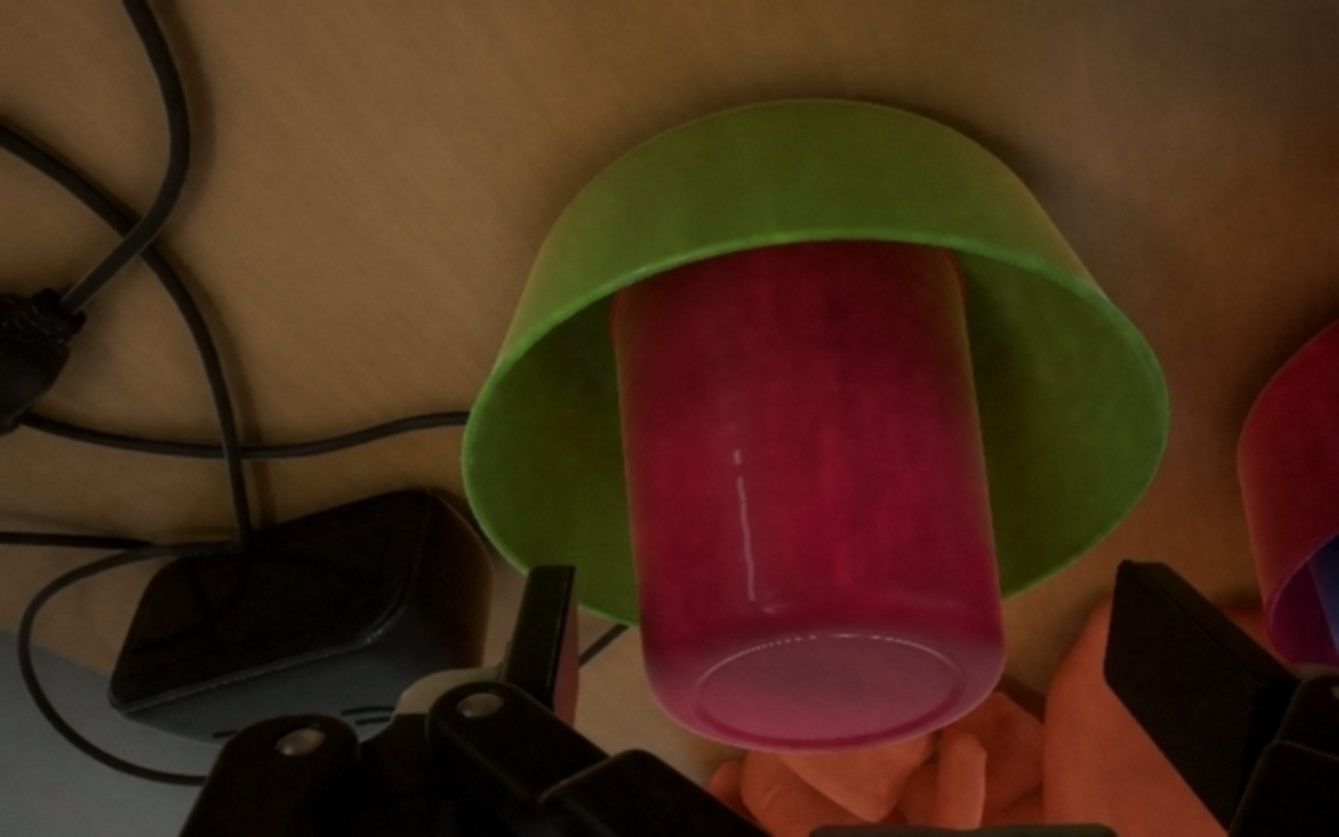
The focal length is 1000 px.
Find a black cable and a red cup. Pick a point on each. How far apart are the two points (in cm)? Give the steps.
Black cable: at (39, 356), depth: about 19.9 cm
Red cup: at (768, 626), depth: about 14.0 cm
Offset in the image plane: about 14.5 cm
Depth offset = 19.9 - 14.0 = 5.9 cm
Distance = sqrt(offset in the image plane^2 + depth offset^2) = sqrt(14.5^2 + 5.9^2) = 15.7 cm
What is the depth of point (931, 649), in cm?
14.5
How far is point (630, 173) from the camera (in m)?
0.16
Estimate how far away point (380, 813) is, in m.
0.10
